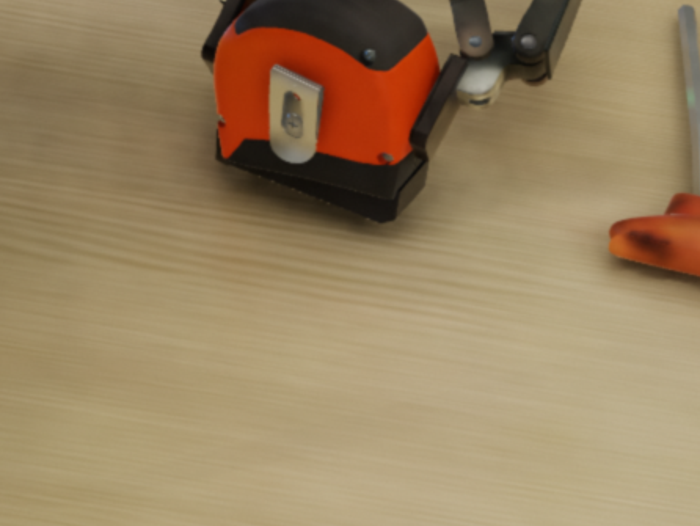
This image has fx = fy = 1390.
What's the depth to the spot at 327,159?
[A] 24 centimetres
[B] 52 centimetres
B

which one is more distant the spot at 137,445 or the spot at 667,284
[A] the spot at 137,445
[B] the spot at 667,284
B

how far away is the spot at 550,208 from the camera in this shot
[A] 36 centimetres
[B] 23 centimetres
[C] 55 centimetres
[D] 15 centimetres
C

